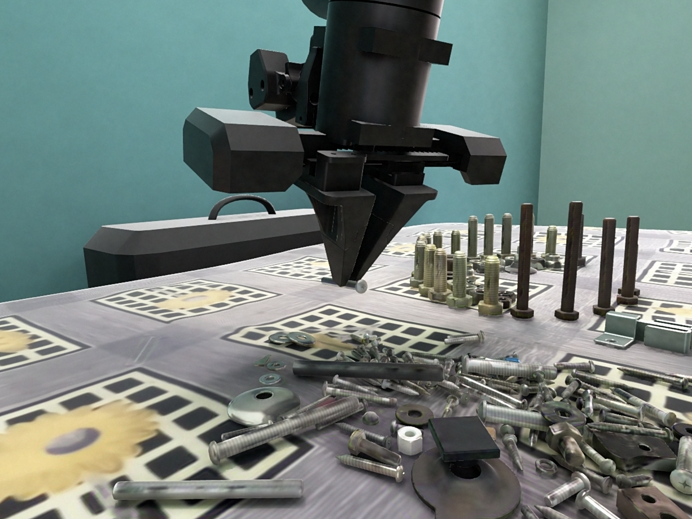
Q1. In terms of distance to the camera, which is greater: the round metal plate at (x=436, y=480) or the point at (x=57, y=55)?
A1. the point at (x=57, y=55)

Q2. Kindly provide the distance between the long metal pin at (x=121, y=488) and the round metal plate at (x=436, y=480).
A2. 10.2 cm

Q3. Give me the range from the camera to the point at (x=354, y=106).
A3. 20.9 cm

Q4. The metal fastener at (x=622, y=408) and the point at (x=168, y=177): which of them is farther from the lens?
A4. the point at (x=168, y=177)

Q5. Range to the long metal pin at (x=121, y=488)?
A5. 13.8 cm

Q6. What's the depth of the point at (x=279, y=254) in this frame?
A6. 62.4 cm

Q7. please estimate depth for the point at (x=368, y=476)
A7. 14.8 cm

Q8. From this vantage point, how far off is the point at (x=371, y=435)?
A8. 16.4 cm

